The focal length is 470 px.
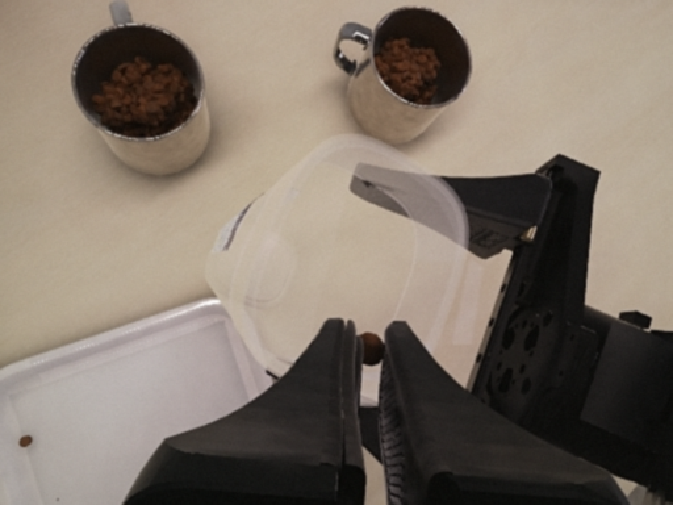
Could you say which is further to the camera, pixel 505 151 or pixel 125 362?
pixel 505 151

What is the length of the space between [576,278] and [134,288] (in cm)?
30.9

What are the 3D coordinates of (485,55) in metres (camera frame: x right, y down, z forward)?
(0.144, -0.190, 0.452)

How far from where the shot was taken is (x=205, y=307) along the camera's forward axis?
35.7 cm

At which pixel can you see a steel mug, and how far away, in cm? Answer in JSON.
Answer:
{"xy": [377, 100], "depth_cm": 36.1}

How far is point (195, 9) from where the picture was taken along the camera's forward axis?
1.308ft

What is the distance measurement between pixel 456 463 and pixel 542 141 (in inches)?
18.08

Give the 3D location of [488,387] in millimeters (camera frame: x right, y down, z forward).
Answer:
(63, 56, 195)

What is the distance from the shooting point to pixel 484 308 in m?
0.42

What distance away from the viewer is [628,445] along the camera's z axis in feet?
0.53

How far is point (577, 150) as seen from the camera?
460 millimetres

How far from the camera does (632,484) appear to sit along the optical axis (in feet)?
1.40

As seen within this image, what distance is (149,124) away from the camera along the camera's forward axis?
0.34 meters

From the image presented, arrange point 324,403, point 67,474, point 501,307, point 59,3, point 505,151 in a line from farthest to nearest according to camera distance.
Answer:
point 505,151
point 59,3
point 67,474
point 501,307
point 324,403

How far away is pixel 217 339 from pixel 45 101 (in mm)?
228

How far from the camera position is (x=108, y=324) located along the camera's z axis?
35.4 cm

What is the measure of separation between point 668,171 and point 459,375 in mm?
309

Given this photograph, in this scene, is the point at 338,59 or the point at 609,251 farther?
the point at 609,251
